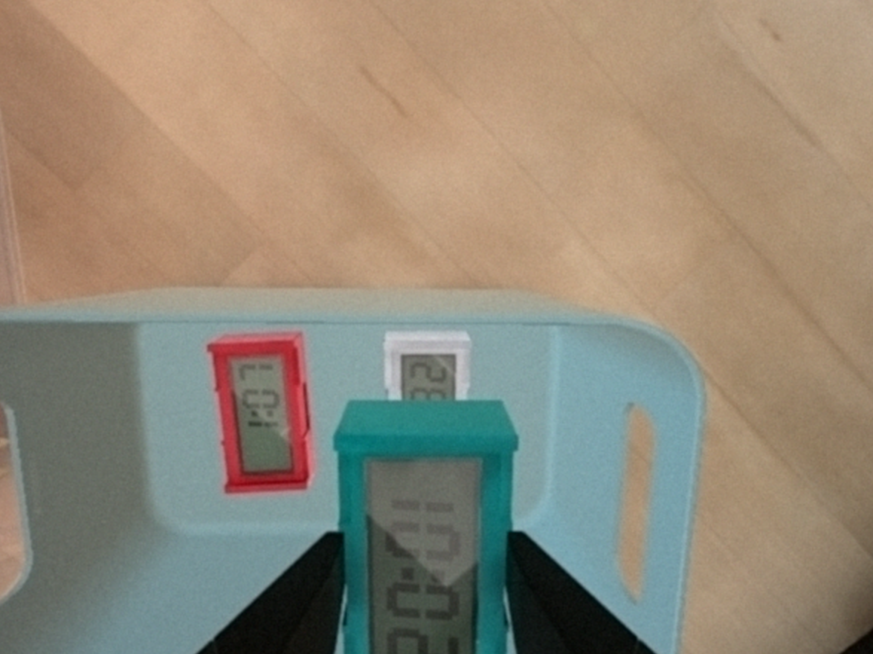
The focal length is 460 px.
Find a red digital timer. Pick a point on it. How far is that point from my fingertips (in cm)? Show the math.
Where the fingertips would meet: at (425, 556), depth ≈ 9.8 cm
Red digital timer: at (261, 375), depth ≈ 17.9 cm
Ahead = object depth − fingertip depth = 17.9 − 9.8 = 8.1 cm
Right of the fingertips ≈ -6.4 cm
Down from the fingertips ≈ -2.4 cm
Distance = √(ahead² + right² + down²) = √(8.1² + (-6.4)² + (-2.4)²) = 10.6 cm
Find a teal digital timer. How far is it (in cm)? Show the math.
Location: (439, 489)
Edge pixels: (345, 558), (505, 558)
Apparent size = 505 − 345 = 160 px
Physical size ≈ 3.1 cm
Distance from the camera = focal length × physical size ÷ apparent size = 460 × 3.1 ÷ 160 = 8.9 cm
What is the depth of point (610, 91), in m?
0.183
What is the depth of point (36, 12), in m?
0.174
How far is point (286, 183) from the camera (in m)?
0.185
